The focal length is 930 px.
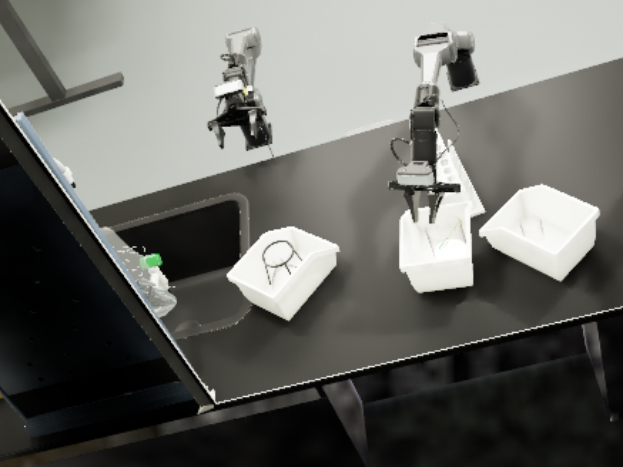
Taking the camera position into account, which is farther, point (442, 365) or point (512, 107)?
point (442, 365)

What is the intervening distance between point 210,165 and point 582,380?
5.959ft

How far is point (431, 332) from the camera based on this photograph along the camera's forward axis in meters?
2.038

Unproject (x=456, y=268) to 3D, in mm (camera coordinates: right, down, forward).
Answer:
(319, 77, 2034)

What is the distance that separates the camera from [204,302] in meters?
2.664

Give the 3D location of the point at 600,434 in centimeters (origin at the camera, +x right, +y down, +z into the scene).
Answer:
(78.9, 55.0, 252.3)

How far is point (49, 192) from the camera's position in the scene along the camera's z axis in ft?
5.230

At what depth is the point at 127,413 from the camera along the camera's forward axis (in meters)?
2.141

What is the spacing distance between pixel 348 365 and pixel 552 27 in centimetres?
220.9

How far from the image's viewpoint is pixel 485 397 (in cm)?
270.8

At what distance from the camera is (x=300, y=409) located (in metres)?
2.372

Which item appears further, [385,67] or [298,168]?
[385,67]

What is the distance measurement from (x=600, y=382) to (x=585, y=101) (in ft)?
2.472

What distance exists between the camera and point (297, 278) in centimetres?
213.1

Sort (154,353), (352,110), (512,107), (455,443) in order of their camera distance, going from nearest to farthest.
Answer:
(154,353)
(512,107)
(455,443)
(352,110)

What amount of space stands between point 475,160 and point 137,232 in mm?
957

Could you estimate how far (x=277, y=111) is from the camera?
3928mm
